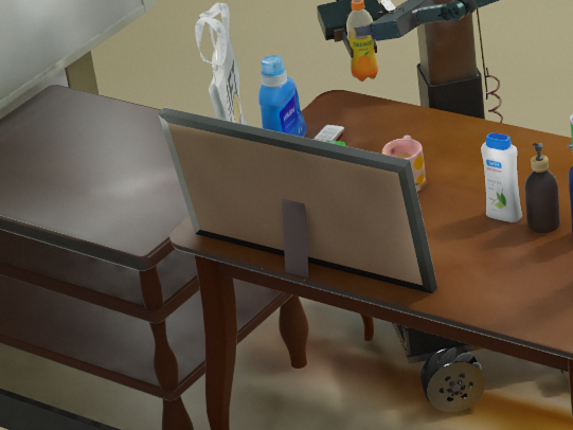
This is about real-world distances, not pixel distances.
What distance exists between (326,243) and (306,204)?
106mm

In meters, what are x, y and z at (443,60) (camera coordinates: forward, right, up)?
(5.041, 0.390, 0.383)

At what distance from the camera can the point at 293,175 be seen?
4.352 metres

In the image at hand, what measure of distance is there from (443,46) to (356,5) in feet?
0.852

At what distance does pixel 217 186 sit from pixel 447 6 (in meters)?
0.703

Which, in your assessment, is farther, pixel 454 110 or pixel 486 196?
pixel 454 110

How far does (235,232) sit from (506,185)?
24.41 inches

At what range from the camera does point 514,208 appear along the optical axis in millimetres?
4545

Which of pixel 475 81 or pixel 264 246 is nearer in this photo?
pixel 264 246

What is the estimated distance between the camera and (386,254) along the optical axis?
14.290 ft

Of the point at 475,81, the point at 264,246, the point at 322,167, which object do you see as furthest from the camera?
the point at 475,81

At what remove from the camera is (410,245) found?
429.1 cm

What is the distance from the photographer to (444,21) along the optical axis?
4988mm

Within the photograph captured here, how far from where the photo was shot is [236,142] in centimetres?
438.5

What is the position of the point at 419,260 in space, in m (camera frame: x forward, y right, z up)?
(4.304, 0.283, -0.095)

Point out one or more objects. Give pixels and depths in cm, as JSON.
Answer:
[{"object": "dark brown pump bottle", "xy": [544, 199], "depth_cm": 445.8}, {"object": "white bottle", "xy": [501, 150], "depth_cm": 447.7}, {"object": "blue detergent bottle", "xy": [272, 101], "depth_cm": 486.2}, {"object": "white gift bag", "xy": [226, 58], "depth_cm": 470.7}]

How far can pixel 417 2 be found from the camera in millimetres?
4844

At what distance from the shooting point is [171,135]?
449.4 centimetres
